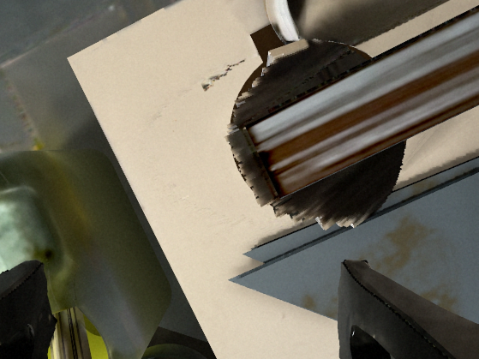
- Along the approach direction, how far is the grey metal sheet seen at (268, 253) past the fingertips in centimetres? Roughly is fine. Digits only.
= 20
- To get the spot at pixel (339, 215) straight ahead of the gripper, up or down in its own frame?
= down
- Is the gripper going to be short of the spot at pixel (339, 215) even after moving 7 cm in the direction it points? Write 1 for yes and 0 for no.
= 1
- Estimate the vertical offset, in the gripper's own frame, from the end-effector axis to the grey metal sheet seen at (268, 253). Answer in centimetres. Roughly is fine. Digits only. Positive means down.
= 12
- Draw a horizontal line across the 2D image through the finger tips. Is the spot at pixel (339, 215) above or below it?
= above
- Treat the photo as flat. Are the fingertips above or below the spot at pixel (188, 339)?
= above
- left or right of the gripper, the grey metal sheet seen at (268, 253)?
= right
